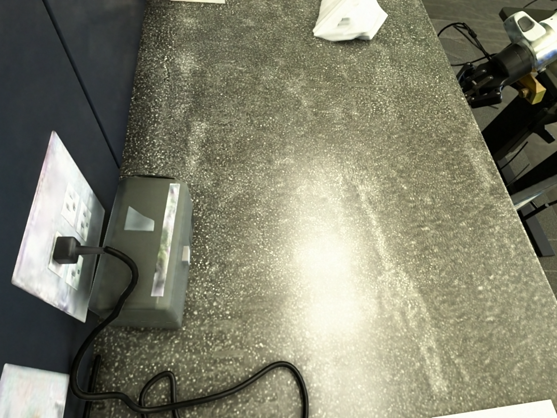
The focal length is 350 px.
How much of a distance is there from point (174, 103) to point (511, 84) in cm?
76.9

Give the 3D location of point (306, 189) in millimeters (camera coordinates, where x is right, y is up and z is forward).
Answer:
(43, 31, 541)

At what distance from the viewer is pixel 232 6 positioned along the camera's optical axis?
0.73 metres

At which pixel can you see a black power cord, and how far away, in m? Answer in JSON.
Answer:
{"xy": [206, 399], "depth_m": 0.379}

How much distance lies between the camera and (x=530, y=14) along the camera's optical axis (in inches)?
44.09

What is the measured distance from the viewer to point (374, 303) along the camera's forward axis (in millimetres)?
469

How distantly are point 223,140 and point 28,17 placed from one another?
1.033ft

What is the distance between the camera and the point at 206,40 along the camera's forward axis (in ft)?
2.20

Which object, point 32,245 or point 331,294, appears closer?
point 32,245

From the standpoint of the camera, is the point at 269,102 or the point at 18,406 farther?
the point at 269,102

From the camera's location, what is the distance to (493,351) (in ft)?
1.51

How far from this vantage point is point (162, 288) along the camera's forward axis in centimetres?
34.3

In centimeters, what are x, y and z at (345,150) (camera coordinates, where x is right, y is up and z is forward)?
(11.3, 9.9, 58.9)

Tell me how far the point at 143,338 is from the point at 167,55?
19.28 inches

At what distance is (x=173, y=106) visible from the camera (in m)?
0.58

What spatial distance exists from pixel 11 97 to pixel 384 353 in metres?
0.46

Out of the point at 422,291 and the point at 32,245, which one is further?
the point at 422,291

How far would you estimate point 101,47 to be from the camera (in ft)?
1.42
